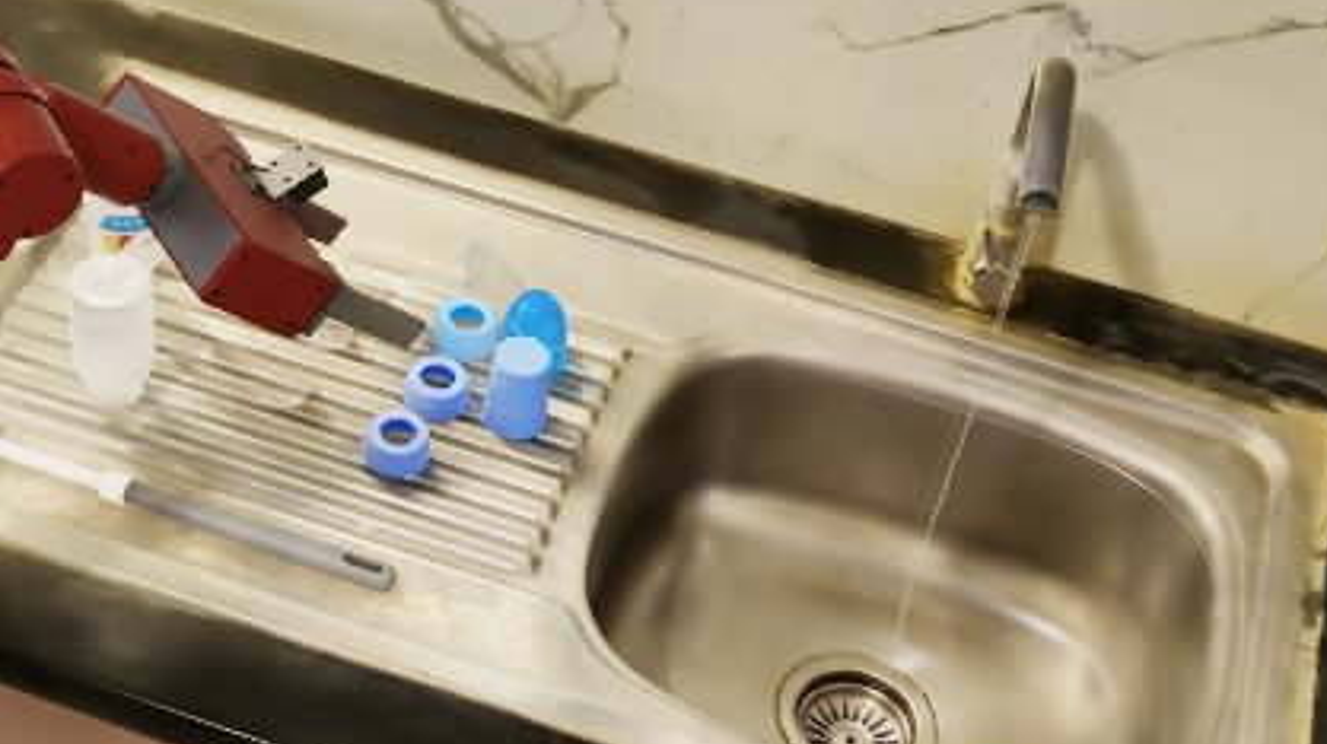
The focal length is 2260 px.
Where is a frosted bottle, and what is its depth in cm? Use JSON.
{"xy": [100, 341], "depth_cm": 144.1}
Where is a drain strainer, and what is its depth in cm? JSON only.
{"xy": [857, 716], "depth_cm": 163.0}
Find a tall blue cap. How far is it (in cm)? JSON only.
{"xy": [520, 389], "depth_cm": 147.3}
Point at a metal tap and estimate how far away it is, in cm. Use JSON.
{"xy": [1042, 109], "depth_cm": 142.2}
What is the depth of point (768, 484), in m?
1.66
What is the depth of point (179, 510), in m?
1.42
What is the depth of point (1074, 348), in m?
1.61
